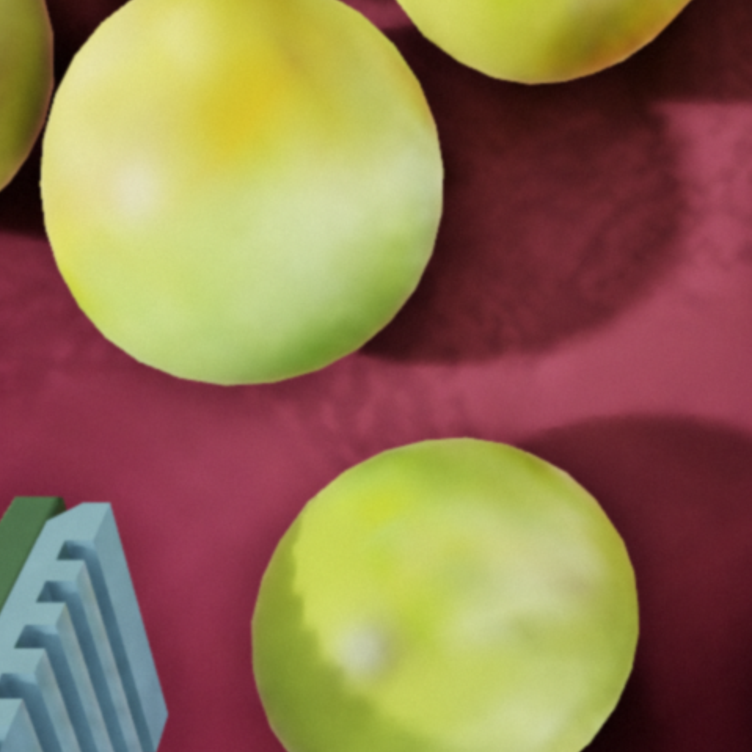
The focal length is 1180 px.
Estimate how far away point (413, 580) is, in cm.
8.6
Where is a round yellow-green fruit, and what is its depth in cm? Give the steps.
Pixel: (463, 620)
Edge pixels: (277, 737), (607, 517)
Span in pixels = √((607 − 277)² + (737 − 517)²) = 397 px
Physical span ≈ 3.1 cm
Depth = focal length × physical span / span in pixels = 1180 × 3.1 / 397 = 9.2 cm
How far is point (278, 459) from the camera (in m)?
0.117
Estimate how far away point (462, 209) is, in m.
0.118
